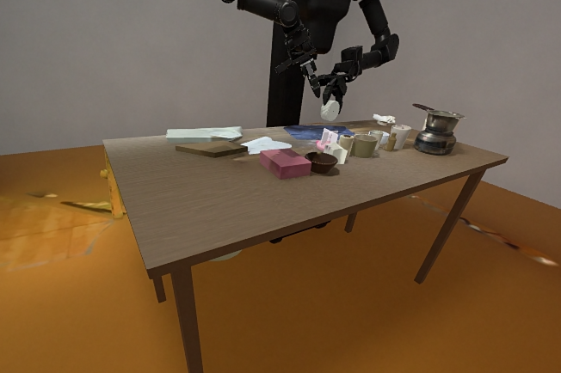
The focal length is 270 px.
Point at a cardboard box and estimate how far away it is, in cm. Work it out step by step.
Location: (218, 149)
Edge pixels: (175, 149), (247, 149)
Size in pixels = 247 - 175 = 72 px
Actual size ~ 27.5 cm
Distance from the camera = focal length * actual size / size in pixels = 270 * 27.5 / 72 = 103.1 cm
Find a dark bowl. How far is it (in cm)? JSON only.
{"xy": [323, 159], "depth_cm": 96.4}
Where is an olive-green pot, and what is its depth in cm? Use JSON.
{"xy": [365, 149], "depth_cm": 104.9}
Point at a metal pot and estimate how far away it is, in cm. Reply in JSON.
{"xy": [440, 117], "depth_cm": 108.9}
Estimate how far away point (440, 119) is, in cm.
109.2
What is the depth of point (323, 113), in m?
1.24
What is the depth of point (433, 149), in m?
1.14
